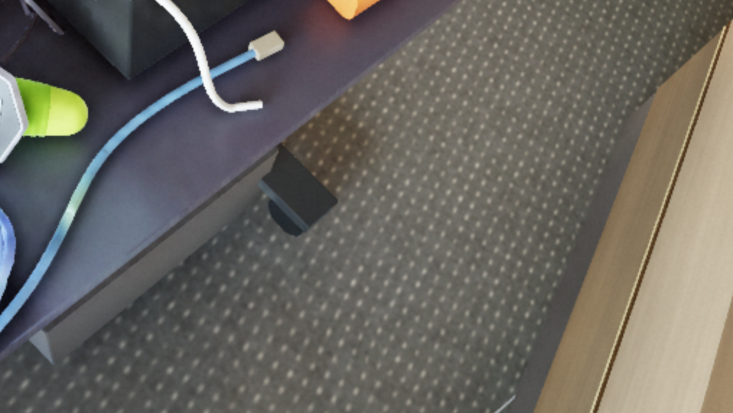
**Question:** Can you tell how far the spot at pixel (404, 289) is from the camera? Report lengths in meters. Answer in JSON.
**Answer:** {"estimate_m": 1.36}

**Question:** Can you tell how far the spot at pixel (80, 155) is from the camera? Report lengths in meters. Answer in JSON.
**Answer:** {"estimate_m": 0.53}

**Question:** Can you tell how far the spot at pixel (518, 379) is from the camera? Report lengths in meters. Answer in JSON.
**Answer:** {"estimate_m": 1.35}

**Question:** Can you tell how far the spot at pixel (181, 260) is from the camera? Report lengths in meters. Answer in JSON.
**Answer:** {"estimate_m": 1.28}

